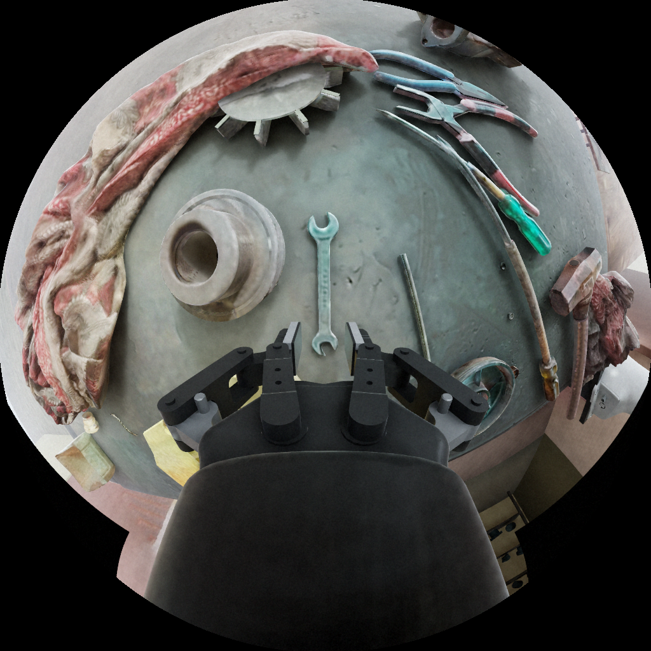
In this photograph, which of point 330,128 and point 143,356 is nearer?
point 330,128

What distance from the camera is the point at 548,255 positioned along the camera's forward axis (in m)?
0.168

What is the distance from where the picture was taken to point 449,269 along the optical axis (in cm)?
17.7

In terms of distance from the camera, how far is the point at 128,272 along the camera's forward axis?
16.9 cm

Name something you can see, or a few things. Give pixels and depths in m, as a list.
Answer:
- spanner (324,289): 0.177 m
- long screwdriver (551,389): 0.201 m
- blue handled pliers (391,81): 0.108 m
- fan impeller (273,96): 0.105 m
- hammer (561,294): 0.151 m
- metal pulley (237,245): 0.104 m

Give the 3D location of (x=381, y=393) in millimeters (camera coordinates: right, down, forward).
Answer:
(19, 24, 74)

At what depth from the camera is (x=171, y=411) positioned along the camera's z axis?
6.6cm

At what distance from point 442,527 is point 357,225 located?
0.596 ft

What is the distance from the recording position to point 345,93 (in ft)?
0.404

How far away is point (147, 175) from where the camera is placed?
12.8 cm

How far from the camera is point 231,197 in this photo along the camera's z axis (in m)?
0.116

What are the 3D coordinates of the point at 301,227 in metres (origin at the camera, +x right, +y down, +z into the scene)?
(-0.019, -0.077, 0.165)

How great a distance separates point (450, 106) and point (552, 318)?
28.3cm

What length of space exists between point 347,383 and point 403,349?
3.9 cm

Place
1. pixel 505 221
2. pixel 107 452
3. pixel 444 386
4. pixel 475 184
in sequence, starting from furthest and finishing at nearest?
1. pixel 107 452
2. pixel 505 221
3. pixel 475 184
4. pixel 444 386

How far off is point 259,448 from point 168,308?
0.191 m

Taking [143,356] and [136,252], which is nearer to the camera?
[136,252]

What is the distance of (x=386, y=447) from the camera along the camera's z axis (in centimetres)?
5.9
